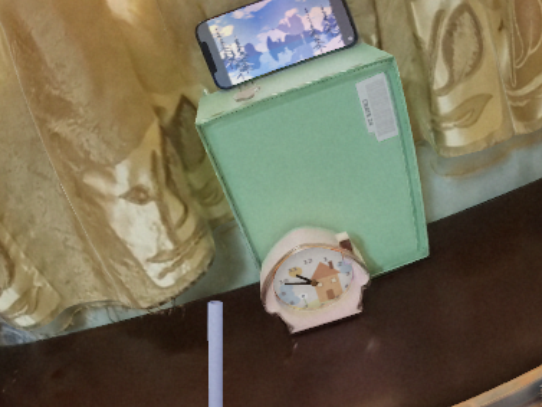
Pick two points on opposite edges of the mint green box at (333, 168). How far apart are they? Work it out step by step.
Actual span: about 20.0 cm
Endpoints: (228, 201), (413, 144)
Apparent span = sqrt((413 - 228)^2 + (201 - 144)^2) = 194 px
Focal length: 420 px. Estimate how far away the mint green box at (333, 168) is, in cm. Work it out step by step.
Distance from the camera = focal length * actual span / apparent span = 420 * 20.0 / 194 = 43.3 cm
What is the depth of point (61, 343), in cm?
58.2
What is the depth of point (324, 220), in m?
0.437
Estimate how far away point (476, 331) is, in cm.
34.5
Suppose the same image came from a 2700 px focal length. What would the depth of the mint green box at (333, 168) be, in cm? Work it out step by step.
Distance from the camera = focal length * actual span / apparent span = 2700 * 20.0 / 194 = 278.4 cm
